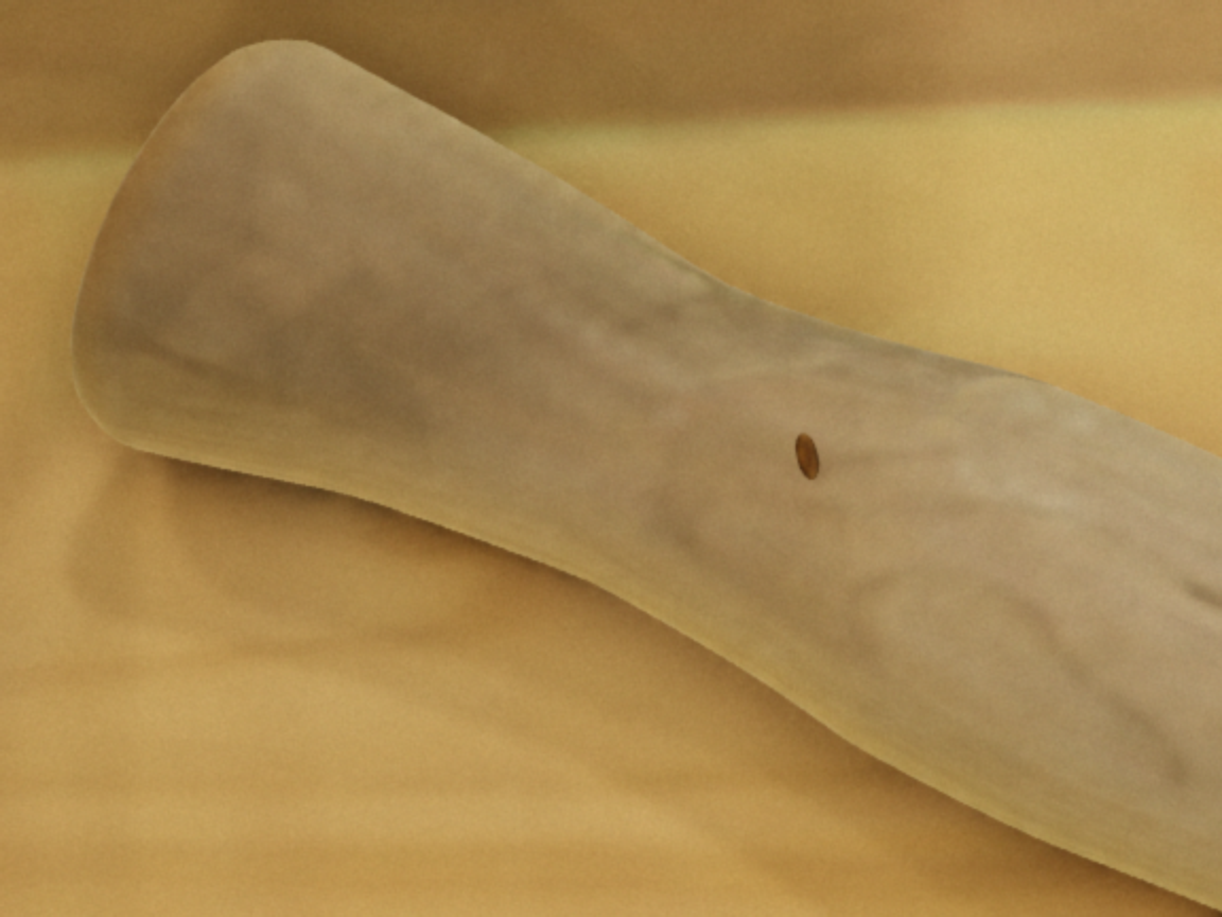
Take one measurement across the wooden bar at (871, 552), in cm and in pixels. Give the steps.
Physical size ≈ 3.6 cm
Edges: (804, 710), (956, 356)
Size in the image = √((956 − 804)² + (710 − 356)²) = 385 px
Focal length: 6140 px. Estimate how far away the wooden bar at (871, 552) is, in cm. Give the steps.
Distance from the camera = focal length × physical size / size in the image = 6140 × 3.6 / 385 = 57.4 cm
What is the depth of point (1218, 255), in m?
0.612
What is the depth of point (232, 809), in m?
0.587
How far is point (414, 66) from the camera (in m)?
0.623
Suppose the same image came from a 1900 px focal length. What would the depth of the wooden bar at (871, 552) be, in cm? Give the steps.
Distance from the camera = focal length × physical size / size in the image = 1900 × 3.6 / 385 = 17.8 cm
